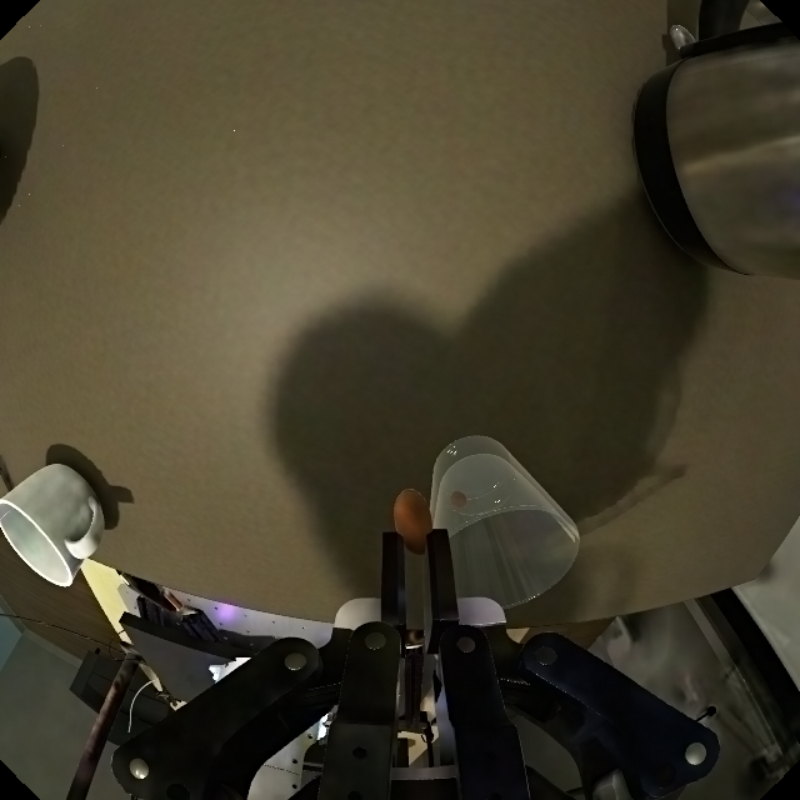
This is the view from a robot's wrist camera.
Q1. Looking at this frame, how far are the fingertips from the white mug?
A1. approx 261 mm

